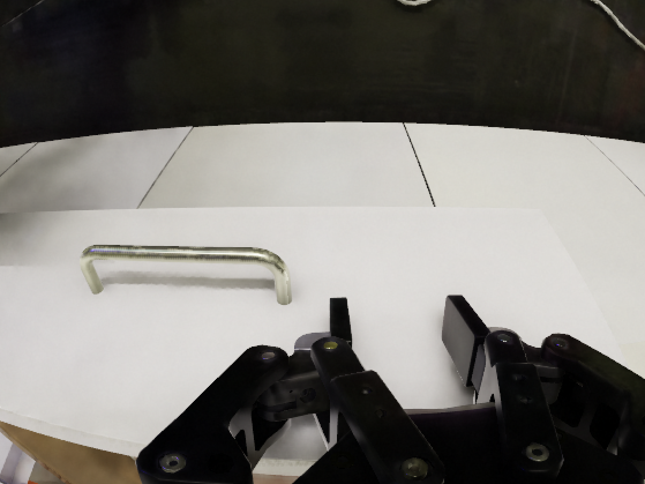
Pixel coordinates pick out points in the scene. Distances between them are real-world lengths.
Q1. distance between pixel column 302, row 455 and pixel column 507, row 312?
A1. About 11.3 centimetres.

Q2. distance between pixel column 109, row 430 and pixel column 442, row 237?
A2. About 19.0 centimetres.

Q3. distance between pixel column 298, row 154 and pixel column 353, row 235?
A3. About 47.6 centimetres.

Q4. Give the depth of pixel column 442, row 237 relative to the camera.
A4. About 22.1 centimetres.

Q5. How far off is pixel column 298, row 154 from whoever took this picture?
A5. About 67.5 centimetres.

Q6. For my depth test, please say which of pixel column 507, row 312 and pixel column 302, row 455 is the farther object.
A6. Pixel column 507, row 312.

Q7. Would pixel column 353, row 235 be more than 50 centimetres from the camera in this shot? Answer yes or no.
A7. No.

